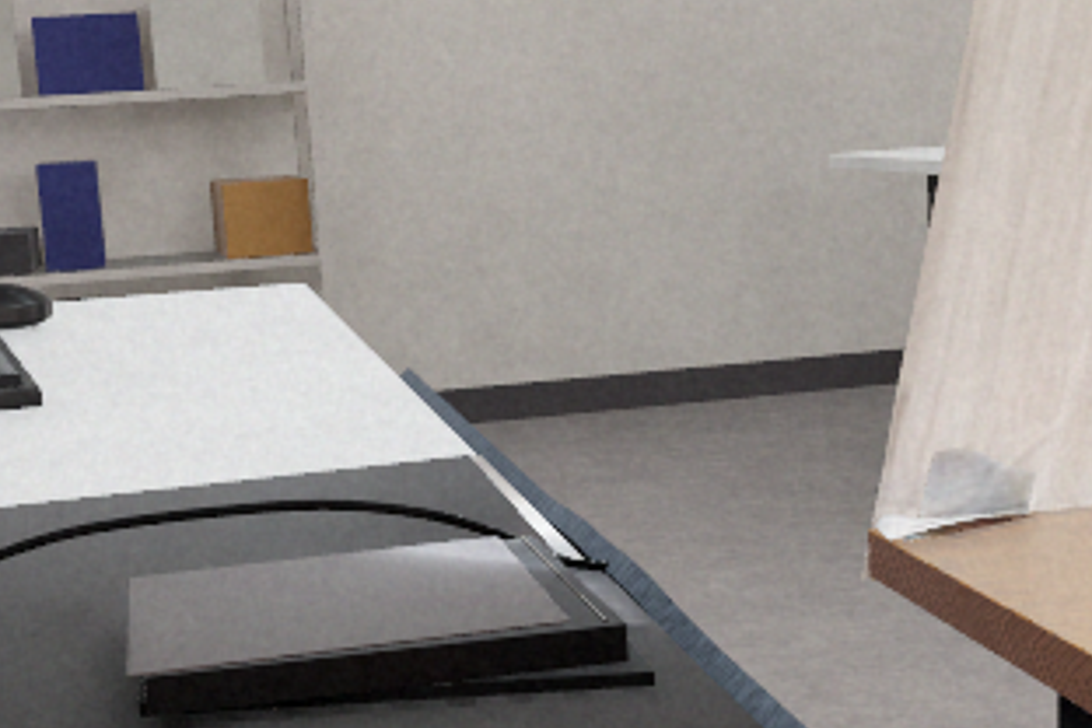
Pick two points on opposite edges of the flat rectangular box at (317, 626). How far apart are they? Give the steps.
Actual span ≈ 13.5 cm
Endpoints: (129, 638), (612, 609)
Span in pixels = √((612 - 129)² + (638 - 609)²) = 484 px
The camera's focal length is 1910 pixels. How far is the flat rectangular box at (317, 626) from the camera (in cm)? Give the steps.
Depth = focal length × actual span / span in pixels = 1910 × 13.5 / 484 = 53.3 cm
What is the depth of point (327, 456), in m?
0.903
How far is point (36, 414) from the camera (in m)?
1.089
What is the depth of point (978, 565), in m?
0.681
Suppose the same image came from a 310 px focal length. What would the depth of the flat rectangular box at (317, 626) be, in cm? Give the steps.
Depth = focal length × actual span / span in pixels = 310 × 13.5 / 484 = 8.6 cm
